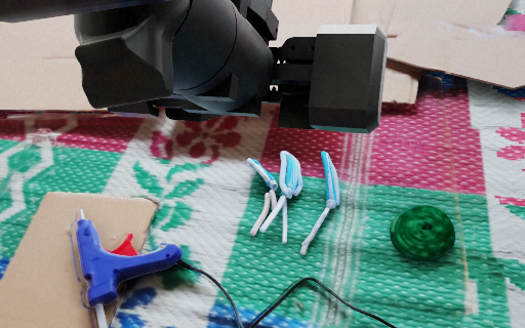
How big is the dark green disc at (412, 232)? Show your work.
True span ~ 6.7 cm
Endpoints: (389, 232), (455, 232)
Apparent span = 455 - 389 = 66 px
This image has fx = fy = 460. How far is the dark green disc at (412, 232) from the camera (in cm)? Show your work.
Distance from the camera = focal length * true span / apparent span = 460 * 6.7 / 66 = 46.7 cm
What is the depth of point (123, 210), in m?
0.581
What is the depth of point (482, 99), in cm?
61.1
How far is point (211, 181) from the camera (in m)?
0.596
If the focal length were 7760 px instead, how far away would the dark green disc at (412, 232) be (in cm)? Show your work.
Distance from the camera = focal length * true span / apparent span = 7760 * 6.7 / 66 = 787.8 cm
